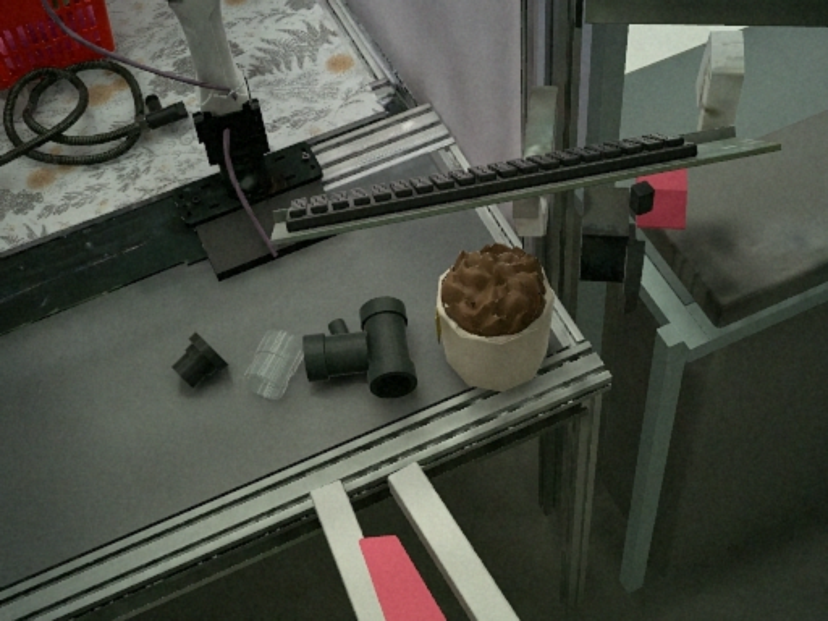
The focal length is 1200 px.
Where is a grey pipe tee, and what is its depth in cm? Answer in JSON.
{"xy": [332, 359], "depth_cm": 143.0}
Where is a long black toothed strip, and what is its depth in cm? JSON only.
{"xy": [304, 214], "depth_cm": 105.2}
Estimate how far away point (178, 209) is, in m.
1.63
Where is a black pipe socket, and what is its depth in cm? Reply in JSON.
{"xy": [188, 363], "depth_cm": 145.1}
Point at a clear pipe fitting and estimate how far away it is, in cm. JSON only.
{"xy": [280, 354], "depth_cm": 143.5}
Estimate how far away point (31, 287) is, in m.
1.59
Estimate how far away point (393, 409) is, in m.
1.44
